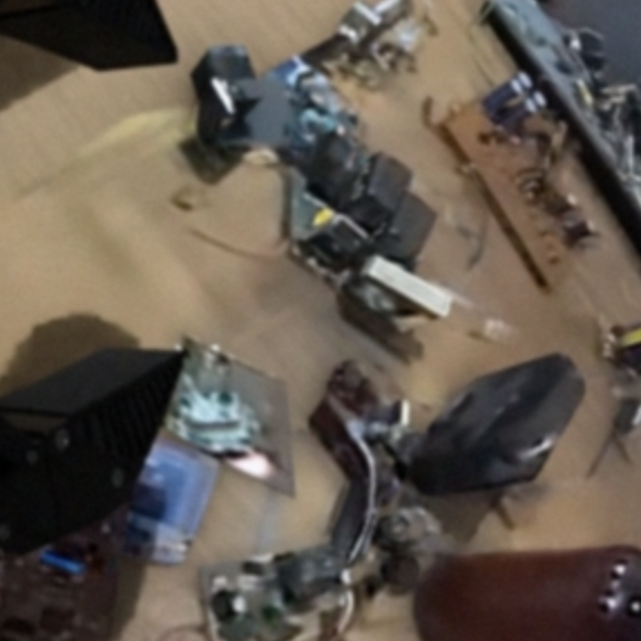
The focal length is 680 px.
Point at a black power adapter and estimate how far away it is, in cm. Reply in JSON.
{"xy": [521, 421], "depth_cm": 31.6}
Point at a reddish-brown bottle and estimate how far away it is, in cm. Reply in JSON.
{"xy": [488, 624], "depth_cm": 28.2}
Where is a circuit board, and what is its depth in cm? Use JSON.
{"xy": [213, 383], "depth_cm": 30.0}
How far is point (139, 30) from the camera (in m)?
0.16
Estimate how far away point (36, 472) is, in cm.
11.3
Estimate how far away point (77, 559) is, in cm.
21.9
